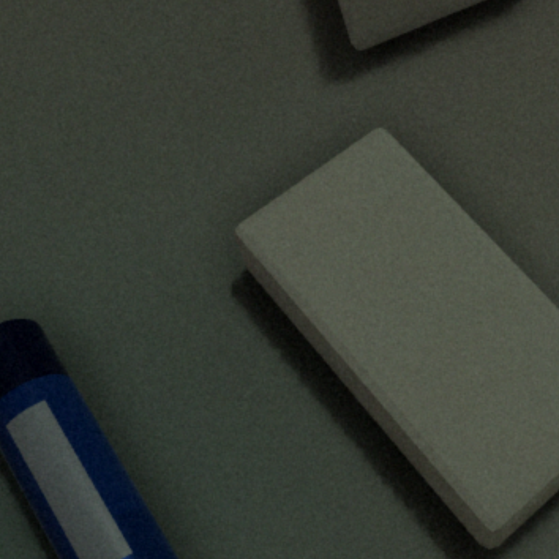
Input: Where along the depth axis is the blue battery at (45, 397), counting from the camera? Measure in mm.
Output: 149mm.
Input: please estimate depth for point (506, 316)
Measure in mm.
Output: 143mm.
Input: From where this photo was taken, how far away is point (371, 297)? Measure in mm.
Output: 147mm.
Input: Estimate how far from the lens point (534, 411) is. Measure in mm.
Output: 136mm.
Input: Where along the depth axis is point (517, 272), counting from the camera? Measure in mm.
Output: 146mm.
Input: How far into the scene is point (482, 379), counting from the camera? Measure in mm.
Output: 139mm.
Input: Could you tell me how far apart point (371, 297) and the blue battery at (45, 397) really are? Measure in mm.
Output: 50mm.
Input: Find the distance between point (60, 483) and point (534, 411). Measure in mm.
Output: 68mm.
